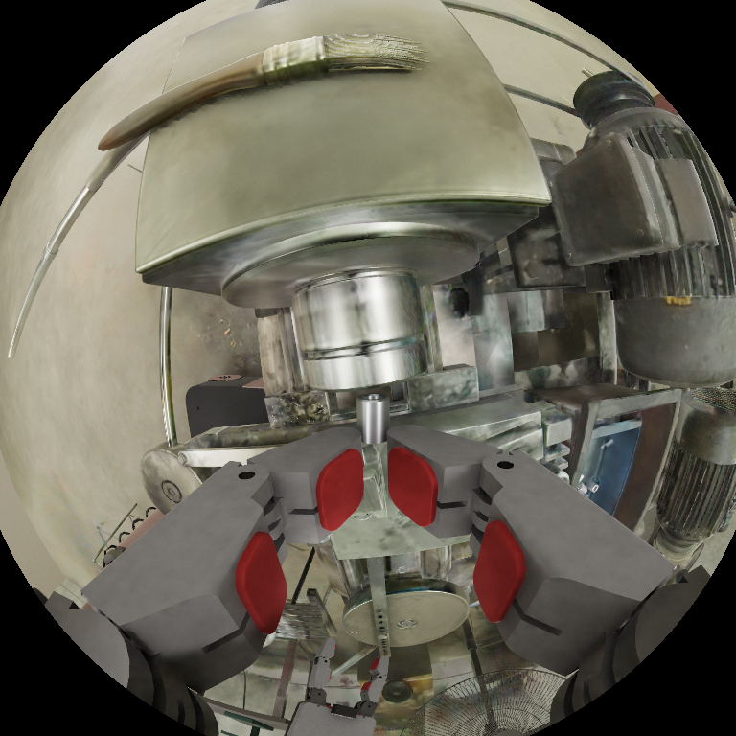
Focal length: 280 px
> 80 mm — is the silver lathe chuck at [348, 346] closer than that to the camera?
No
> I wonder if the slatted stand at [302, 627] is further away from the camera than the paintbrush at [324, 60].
Yes
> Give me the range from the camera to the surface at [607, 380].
384 mm
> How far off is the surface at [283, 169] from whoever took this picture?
69 mm
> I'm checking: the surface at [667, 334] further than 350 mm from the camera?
No
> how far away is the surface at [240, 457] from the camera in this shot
207 mm
